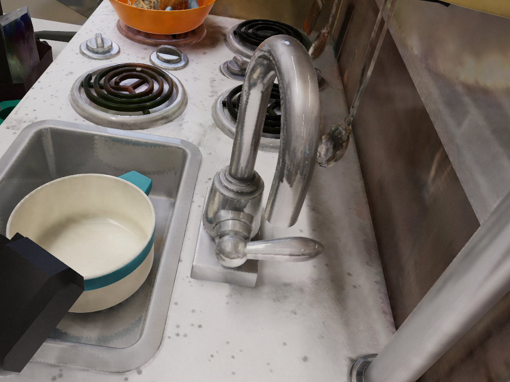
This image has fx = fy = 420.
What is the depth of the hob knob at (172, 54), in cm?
54.0
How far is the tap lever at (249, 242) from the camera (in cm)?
29.5
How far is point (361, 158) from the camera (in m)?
0.468
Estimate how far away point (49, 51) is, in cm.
120.3
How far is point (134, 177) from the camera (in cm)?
41.9
